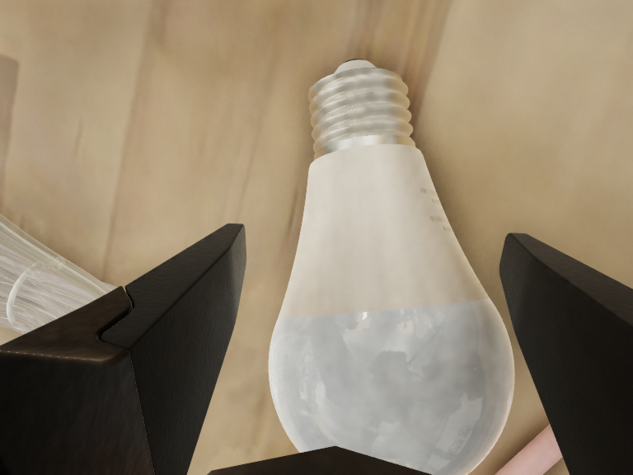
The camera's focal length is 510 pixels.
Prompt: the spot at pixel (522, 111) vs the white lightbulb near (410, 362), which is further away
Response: spot at pixel (522, 111)

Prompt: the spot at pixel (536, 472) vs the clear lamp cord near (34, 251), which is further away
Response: spot at pixel (536, 472)

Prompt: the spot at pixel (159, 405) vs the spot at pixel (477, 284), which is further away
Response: spot at pixel (477, 284)

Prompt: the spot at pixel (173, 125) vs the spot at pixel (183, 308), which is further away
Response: spot at pixel (173, 125)

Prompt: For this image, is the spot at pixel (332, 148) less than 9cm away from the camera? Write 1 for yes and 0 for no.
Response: 0

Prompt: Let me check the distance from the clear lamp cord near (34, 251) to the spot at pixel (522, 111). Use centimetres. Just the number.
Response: 12.7

